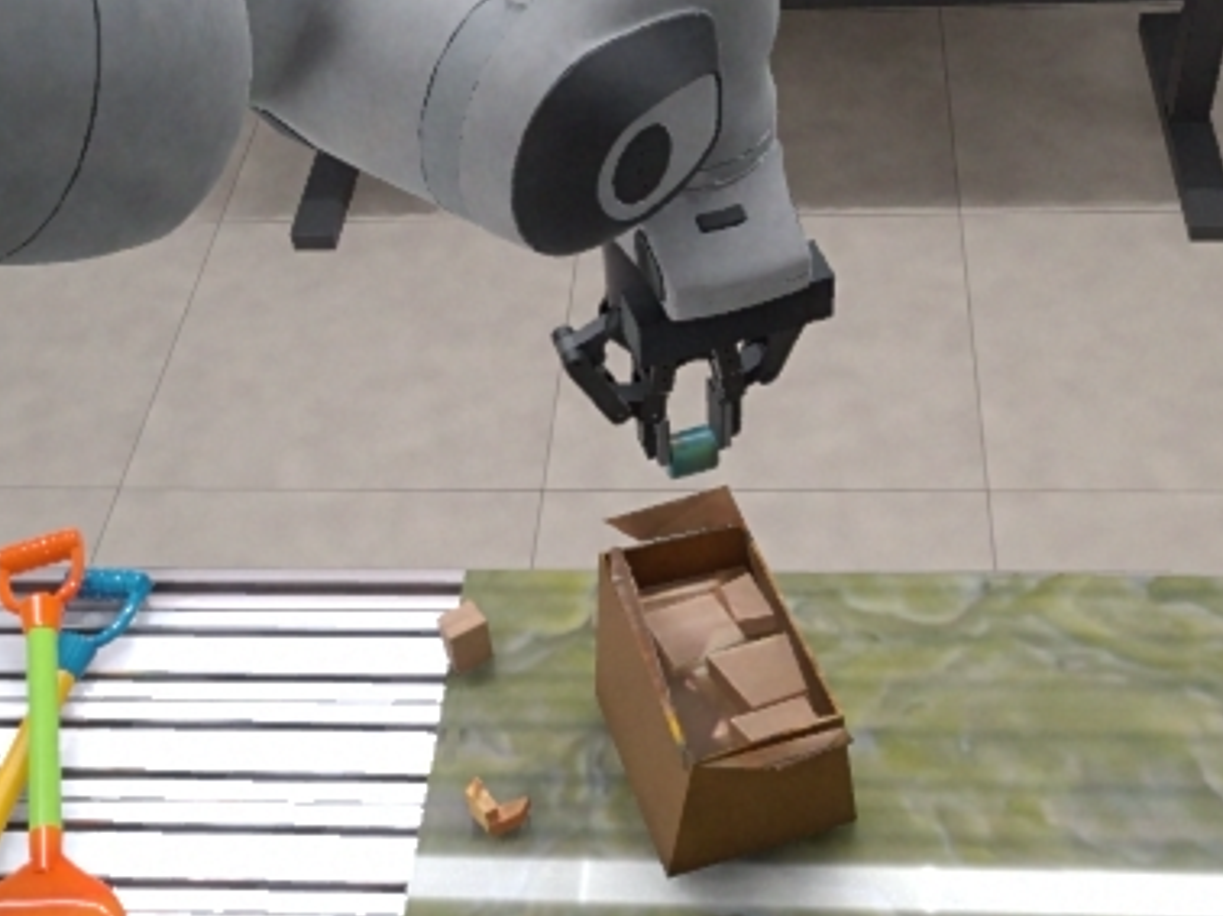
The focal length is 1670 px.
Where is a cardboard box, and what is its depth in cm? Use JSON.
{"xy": [687, 814], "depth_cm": 96.0}
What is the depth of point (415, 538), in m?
2.245
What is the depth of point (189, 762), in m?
1.105
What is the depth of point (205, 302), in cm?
261.1
